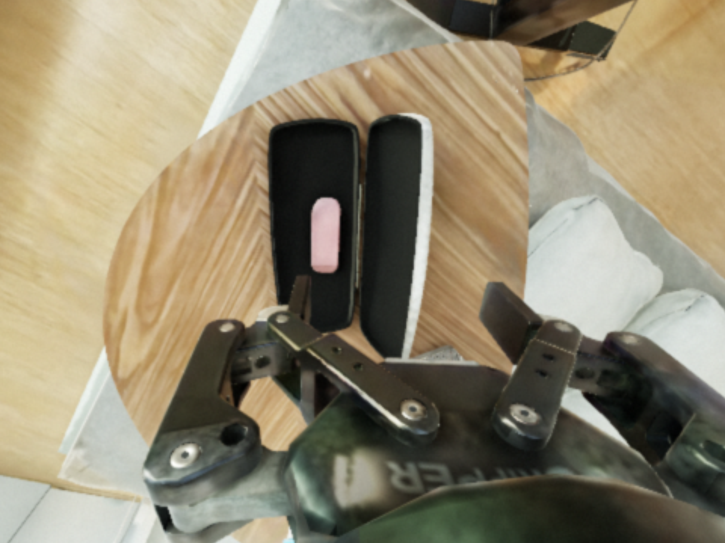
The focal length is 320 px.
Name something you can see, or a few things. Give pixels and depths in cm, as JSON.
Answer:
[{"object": "glasses case", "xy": [396, 263], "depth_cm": 22.8}]

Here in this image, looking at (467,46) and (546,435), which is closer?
(546,435)

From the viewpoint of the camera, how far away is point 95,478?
0.93 m

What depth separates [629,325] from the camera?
0.77 meters

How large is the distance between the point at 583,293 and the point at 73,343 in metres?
1.82

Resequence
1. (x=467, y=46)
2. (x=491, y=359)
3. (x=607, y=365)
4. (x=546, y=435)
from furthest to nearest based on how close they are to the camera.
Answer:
(x=491, y=359)
(x=467, y=46)
(x=607, y=365)
(x=546, y=435)

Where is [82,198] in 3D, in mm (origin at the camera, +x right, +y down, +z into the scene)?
(-1037, -266, 1061)

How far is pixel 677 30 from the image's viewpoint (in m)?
1.20

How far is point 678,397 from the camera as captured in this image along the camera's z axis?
96mm

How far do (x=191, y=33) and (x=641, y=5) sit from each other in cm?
141.5

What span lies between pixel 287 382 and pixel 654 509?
9.6 cm

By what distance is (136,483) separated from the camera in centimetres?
93.6

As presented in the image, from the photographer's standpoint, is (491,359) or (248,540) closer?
(491,359)

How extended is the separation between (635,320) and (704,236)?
45.90 inches

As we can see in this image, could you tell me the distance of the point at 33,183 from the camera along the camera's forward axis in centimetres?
101.6

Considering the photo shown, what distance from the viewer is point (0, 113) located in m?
0.93

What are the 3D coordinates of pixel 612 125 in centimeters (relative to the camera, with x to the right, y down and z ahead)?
(87.3, -51.8, 129.0)

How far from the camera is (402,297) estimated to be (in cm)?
22.6
